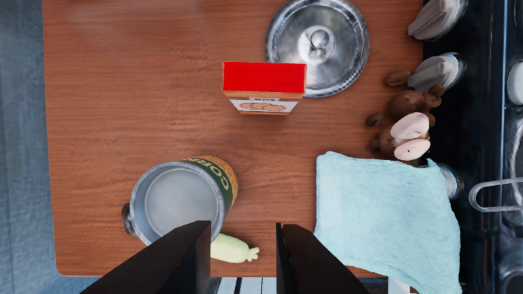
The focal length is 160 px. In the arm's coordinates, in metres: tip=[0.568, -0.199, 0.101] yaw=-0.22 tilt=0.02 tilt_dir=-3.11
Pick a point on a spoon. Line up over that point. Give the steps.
Spoon: at (241, 252)
Spot straight below the gripper: (256, 186)
Offset right in the picture: about -0.014 m
Offset up in the picture: about -0.061 m
Picture right, in the arm's axes = (cos(yaw), sin(yaw)) = (cos(-0.22), sin(-0.22)) = (0.976, -0.218)
Picture up, in the arm's axes = (-sin(yaw), cos(yaw)) = (0.218, 0.976)
Move = offset right * picture right + offset up * picture up = -0.014 * (0.976, -0.218) + (-0.061) * (0.218, 0.976) = (-0.027, -0.056) m
Target = tip + move = (0.568, -0.199) + (-0.027, -0.056) = (0.541, -0.255) m
Distance to move = sqrt((-0.027)^2 + (-0.056)^2) = 0.062 m
Lined up to begin with (within 0.02 m)? 0.062 >= 0.02, so no
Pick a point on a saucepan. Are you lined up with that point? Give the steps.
Saucepan: at (472, 198)
Spot straight below the gripper: (256, 186)
Offset right in the picture: about 0.113 m
Offset up in the picture: about 0.017 m (as if seen from straight overhead; perspective puts the point's pixel below the landing spot)
Picture right, in the arm's axes = (cos(yaw), sin(yaw)) = (cos(-0.22), sin(-0.22)) = (0.976, -0.218)
Picture up, in the arm's axes = (-sin(yaw), cos(yaw)) = (0.218, 0.976)
Move = offset right * picture right + offset up * picture up = 0.113 * (0.976, -0.218) + 0.017 * (0.218, 0.976) = (0.114, -0.008) m
Target = tip + move = (0.568, -0.199) + (0.114, -0.008) = (0.682, -0.207) m
Distance to move = sqrt(0.114^2 + (-0.008)^2) = 0.114 m
Lined up (within 0.02 m)? 0.114 >= 0.02, so no
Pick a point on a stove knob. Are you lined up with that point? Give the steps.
Stove knob: at (425, 71)
Spot straight below the gripper: (256, 186)
Offset right in the picture: about 0.147 m
Offset up in the picture: about 0.106 m
Picture right, in the arm's axes = (cos(yaw), sin(yaw)) = (cos(-0.22), sin(-0.22)) = (0.976, -0.218)
Picture up, in the arm's axes = (-sin(yaw), cos(yaw)) = (0.218, 0.976)
Move = offset right * picture right + offset up * picture up = 0.147 * (0.976, -0.218) + 0.106 * (0.218, 0.976) = (0.167, 0.071) m
Target = tip + move = (0.568, -0.199) + (0.167, 0.071) = (0.735, -0.128) m
Distance to move = sqrt(0.167^2 + 0.071^2) = 0.181 m
Lined up (within 0.02 m)? 0.181 >= 0.02, so no
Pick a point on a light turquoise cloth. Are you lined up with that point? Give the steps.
Light turquoise cloth: at (373, 233)
Spot straight below the gripper: (256, 186)
Offset right in the picture: about 0.111 m
Offset up in the picture: about -0.041 m
Picture right, in the arm's axes = (cos(yaw), sin(yaw)) = (cos(-0.22), sin(-0.22)) = (0.976, -0.218)
Picture up, in the arm's axes = (-sin(yaw), cos(yaw)) = (0.218, 0.976)
Move = offset right * picture right + offset up * picture up = 0.111 * (0.976, -0.218) + (-0.041) * (0.218, 0.976) = (0.099, -0.064) m
Target = tip + move = (0.568, -0.199) + (0.099, -0.064) = (0.667, -0.263) m
Distance to move = sqrt(0.099^2 + (-0.064)^2) = 0.118 m
Lined up (within 0.02 m)? 0.118 >= 0.02, so no
